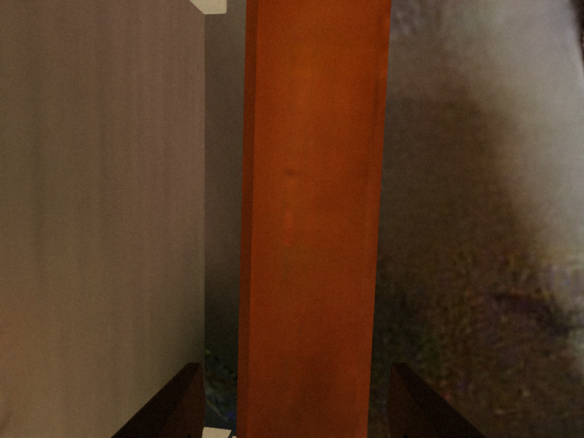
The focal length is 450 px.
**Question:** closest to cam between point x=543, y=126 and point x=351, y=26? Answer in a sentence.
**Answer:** In this photo, of point x=543, y=126 and point x=351, y=26, the one closer to the camera is point x=351, y=26.

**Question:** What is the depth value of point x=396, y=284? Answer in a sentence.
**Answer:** Looking through the camera, point x=396, y=284 is about 39.7 cm away.

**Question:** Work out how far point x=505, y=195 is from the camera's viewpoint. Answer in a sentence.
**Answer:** Measured from the camera, point x=505, y=195 is 37.4 cm away.

